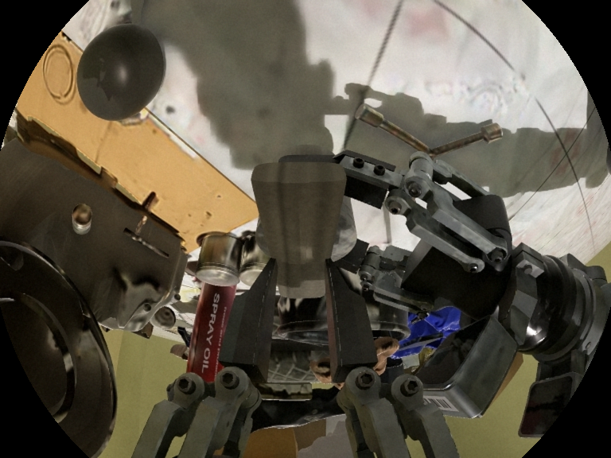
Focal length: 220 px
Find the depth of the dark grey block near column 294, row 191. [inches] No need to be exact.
3 inches
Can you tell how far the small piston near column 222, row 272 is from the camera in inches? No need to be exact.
9 inches
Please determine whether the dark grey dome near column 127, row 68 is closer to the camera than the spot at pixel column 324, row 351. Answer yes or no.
yes
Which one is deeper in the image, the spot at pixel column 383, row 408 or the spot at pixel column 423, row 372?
the spot at pixel column 423, row 372
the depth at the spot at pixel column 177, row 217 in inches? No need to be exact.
9 inches
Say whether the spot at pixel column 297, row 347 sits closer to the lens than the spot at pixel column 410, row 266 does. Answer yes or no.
no
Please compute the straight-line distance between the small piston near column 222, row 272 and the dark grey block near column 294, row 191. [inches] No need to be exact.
8 inches
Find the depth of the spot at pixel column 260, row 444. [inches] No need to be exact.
11 inches
